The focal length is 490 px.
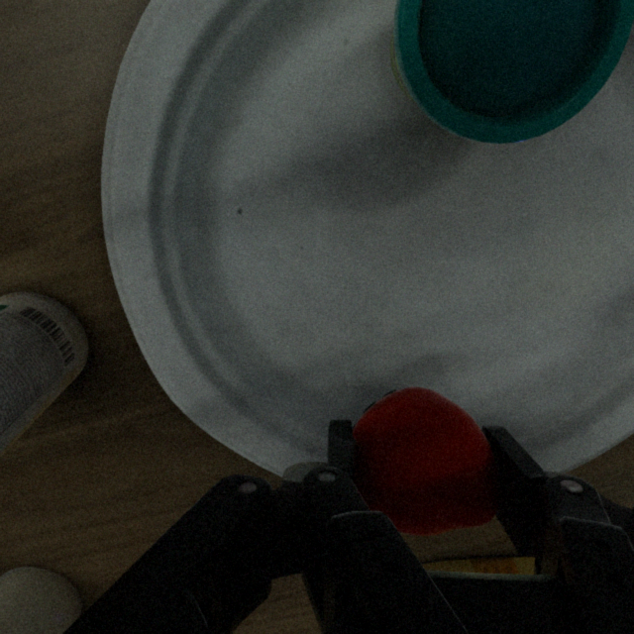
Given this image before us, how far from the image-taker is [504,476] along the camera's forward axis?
139 mm

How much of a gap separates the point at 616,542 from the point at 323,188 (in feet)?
0.431

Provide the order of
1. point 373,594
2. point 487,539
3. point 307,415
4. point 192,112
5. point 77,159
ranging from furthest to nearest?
1. point 487,539
2. point 307,415
3. point 77,159
4. point 192,112
5. point 373,594

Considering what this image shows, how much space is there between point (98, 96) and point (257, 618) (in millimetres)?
256

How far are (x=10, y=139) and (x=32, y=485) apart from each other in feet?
0.506

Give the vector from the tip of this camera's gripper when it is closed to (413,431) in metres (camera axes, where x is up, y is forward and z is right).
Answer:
(0.011, -0.026, -0.005)

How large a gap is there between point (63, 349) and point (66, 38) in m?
0.105

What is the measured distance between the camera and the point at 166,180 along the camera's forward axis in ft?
0.523

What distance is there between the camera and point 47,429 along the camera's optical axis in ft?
0.715

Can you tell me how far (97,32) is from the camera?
0.521 feet

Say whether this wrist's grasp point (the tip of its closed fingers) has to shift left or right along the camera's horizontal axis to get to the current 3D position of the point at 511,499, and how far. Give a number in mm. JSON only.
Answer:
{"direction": "right", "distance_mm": 20}

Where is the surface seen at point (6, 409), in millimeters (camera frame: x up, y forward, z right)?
(-28, 149, -94)

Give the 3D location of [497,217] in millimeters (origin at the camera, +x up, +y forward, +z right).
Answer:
(36, 177, 65)

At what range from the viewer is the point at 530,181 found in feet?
0.564

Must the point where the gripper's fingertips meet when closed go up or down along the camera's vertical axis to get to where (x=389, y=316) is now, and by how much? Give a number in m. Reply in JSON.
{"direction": "up", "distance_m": 0.044}

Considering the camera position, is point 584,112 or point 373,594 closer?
point 373,594

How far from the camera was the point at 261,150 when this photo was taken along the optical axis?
0.170 m

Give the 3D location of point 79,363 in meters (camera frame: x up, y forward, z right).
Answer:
(-0.018, 0.195, -0.093)

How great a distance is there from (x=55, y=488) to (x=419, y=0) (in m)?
0.241

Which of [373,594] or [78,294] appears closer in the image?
[373,594]

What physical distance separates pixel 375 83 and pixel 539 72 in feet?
0.197

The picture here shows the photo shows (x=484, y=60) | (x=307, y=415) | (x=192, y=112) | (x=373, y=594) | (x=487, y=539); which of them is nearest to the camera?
(x=373, y=594)

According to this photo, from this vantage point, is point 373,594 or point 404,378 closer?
point 373,594

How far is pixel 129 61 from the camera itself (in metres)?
0.140

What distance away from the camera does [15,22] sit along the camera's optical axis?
15.8 cm

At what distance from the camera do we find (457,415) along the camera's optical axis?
0.476 ft

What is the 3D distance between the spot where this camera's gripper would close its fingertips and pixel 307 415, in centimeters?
5.1
